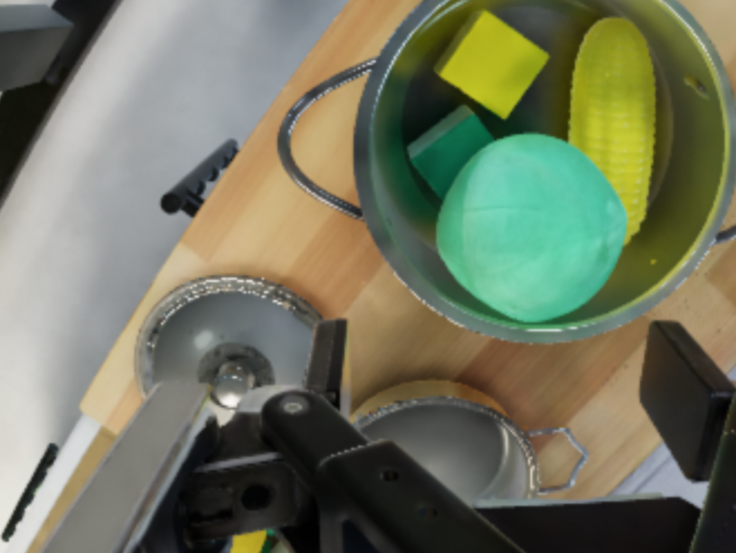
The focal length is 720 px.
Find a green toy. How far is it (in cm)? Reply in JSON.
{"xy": [551, 238], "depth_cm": 22.0}
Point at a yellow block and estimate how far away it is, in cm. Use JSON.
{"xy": [497, 72], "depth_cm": 24.6}
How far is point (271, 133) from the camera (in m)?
0.284
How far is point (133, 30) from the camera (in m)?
0.787
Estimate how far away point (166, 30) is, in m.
0.789
